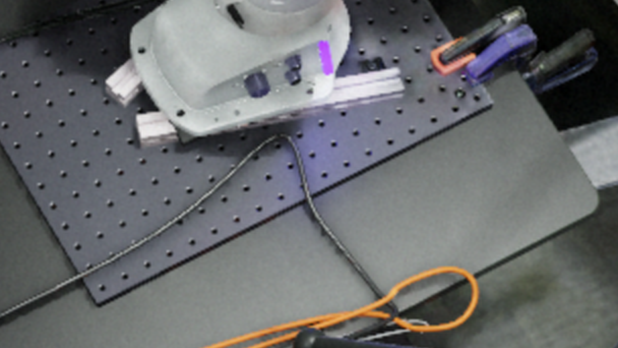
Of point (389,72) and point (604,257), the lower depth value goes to point (389,72).
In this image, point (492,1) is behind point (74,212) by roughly 0.98 m.
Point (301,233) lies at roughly 4.52 m from the camera.
